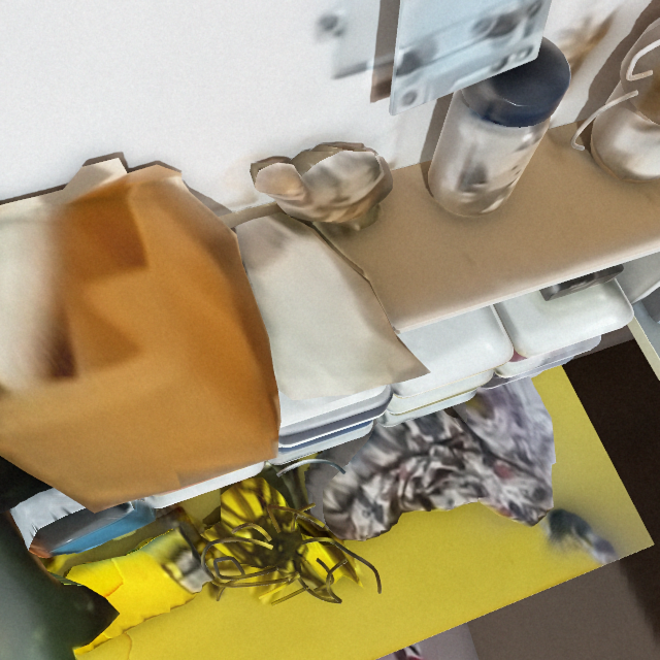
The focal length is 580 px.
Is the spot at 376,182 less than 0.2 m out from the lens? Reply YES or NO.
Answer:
NO.
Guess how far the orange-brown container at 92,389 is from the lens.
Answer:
0.32 m.
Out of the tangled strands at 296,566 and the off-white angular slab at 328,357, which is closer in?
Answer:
The off-white angular slab.
